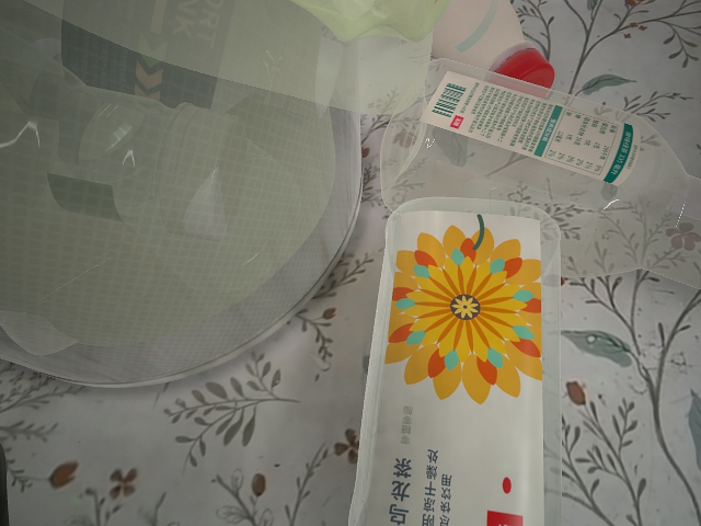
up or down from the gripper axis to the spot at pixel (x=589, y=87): up
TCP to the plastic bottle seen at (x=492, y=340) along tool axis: 4 inches
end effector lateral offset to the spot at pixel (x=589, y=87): right by 5 inches
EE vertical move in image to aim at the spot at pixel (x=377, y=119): up
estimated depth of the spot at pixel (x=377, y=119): 11 inches
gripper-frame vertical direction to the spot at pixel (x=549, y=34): up
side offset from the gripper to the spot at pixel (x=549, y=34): right by 4 inches
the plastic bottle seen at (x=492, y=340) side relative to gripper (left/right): right
